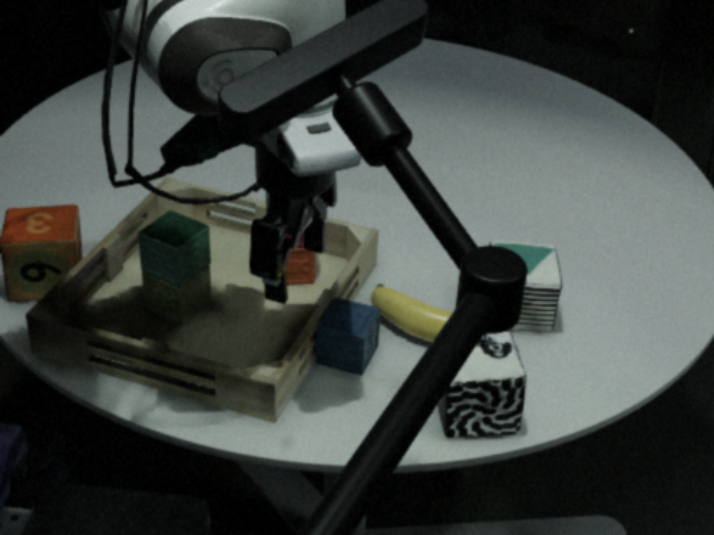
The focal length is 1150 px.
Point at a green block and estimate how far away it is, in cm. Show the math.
Location: (165, 257)
Endpoints: (137, 233), (210, 262)
Size in pixels = sqrt((210 - 137)**2 + (262 - 233)**2) = 79 px
Physical size ~ 8.8 cm
Distance = focal length * physical size / size in pixels = 1150 * 8.8 / 79 = 128.1 cm
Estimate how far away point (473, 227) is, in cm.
148.9
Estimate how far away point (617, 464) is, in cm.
219.6
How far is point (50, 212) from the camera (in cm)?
128.7
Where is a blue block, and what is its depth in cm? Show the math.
Location: (347, 330)
Endpoints: (339, 369), (355, 302)
Size in pixels = sqrt((355 - 339)**2 + (369 - 302)**2) = 69 px
Physical size ~ 7.4 cm
Distance = focal length * physical size / size in pixels = 1150 * 7.4 / 69 = 123.3 cm
